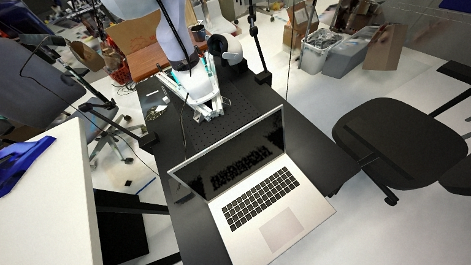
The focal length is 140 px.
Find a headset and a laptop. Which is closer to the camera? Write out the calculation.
Headset: at (229, 52), depth ≈ 62.2 cm
Laptop: at (262, 184), depth ≈ 45.2 cm
Compare the depths: 45.2 < 62.2
Answer: laptop
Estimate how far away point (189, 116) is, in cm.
65.2
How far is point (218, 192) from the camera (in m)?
0.437
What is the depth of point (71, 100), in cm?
126.7
